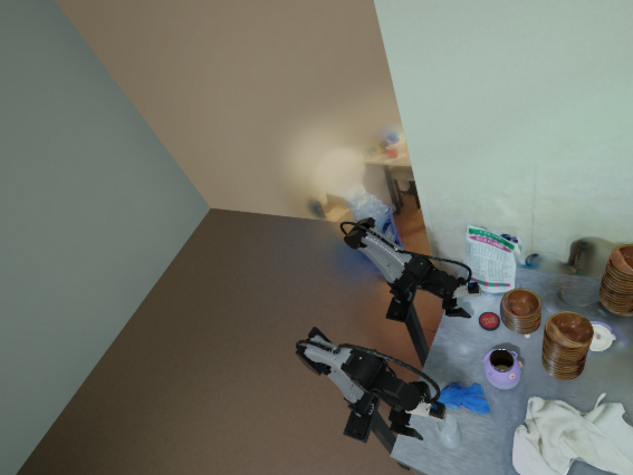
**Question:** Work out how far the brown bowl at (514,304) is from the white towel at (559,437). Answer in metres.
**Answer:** Just about 0.40 meters.

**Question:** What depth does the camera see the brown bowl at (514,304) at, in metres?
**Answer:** Approximately 1.41 meters.

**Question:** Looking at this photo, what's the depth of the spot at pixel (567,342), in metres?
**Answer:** Approximately 1.18 meters.

